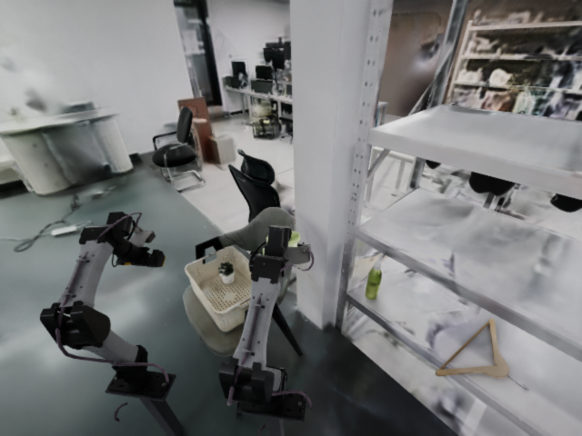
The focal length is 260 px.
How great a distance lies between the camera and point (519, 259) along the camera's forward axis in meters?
0.958

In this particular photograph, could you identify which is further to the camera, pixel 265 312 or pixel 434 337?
pixel 434 337

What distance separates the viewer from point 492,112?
3.483ft

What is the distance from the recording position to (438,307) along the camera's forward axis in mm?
1293

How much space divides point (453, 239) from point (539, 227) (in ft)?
1.329

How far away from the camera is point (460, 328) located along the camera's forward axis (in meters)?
1.197

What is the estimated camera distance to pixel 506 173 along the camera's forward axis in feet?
2.170

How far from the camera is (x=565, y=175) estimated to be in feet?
1.912

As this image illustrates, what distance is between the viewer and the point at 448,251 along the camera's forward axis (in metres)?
1.005

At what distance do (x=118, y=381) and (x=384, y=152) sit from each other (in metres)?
1.301

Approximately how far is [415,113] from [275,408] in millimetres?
1227

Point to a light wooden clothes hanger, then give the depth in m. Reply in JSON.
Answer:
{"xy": [501, 365], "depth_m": 1.040}

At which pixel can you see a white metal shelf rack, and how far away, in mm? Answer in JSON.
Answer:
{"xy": [451, 252], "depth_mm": 1000}

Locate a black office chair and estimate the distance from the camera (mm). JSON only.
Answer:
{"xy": [261, 191], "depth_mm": 1664}

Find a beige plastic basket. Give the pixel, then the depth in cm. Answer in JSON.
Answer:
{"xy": [202, 282], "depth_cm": 129.1}

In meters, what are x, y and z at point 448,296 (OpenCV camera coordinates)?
(0.818, 0.408, 1.346)

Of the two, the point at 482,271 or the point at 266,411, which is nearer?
the point at 266,411

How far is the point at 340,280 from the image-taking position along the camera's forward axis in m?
1.370

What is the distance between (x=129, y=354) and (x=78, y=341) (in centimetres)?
20.7

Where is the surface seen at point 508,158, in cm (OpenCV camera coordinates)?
(54.7, -15.0, 65.2)

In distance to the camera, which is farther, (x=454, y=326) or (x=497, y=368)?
(x=454, y=326)
